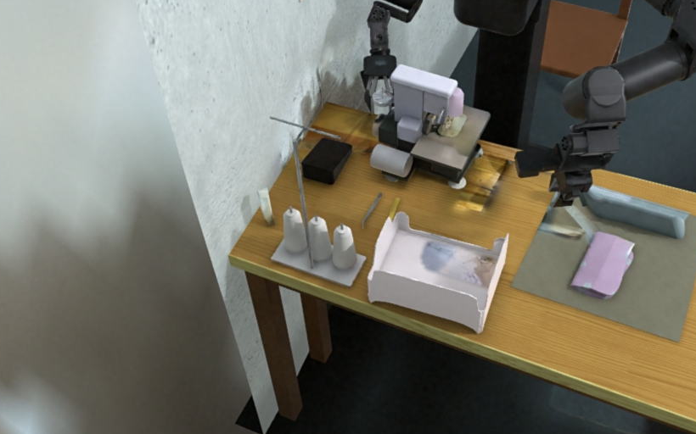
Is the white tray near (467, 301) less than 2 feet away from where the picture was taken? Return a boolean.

False

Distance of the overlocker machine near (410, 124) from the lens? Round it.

About 6 feet.

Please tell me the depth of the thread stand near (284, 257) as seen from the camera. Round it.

About 6 feet.

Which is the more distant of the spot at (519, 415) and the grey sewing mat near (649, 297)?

The spot at (519, 415).

